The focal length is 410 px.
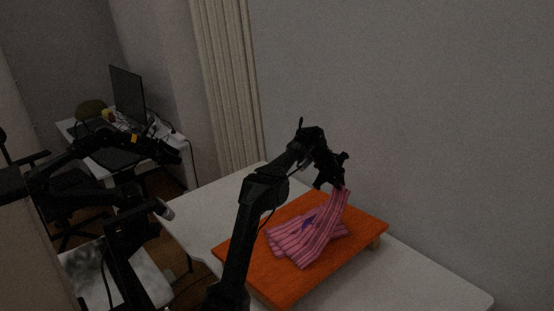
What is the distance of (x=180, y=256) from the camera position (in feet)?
8.684

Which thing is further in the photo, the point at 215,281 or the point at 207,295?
the point at 215,281

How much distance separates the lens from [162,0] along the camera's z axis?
249.3 cm

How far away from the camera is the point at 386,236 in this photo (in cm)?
153.2

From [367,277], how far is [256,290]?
1.248ft

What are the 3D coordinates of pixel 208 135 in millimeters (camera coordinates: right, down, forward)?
(-497, -147, 3005)

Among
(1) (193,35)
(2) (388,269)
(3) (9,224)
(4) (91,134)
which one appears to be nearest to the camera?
(3) (9,224)

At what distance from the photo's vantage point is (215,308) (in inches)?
34.36

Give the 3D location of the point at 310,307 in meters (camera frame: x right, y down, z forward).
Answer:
(0.105, 0.471, 1.279)

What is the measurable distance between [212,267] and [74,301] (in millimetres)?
569

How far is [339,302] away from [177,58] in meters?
1.949

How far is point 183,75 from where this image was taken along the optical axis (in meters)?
2.735

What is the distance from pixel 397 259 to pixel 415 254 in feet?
0.233

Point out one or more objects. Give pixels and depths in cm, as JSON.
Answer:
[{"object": "screen", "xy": [132, 83], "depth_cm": 266.6}, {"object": "tea towel", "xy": [302, 237], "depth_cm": 136.8}]

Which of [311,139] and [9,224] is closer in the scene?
[9,224]

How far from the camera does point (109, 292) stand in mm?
1231

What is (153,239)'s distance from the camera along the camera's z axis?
282.5cm

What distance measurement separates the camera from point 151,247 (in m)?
2.761
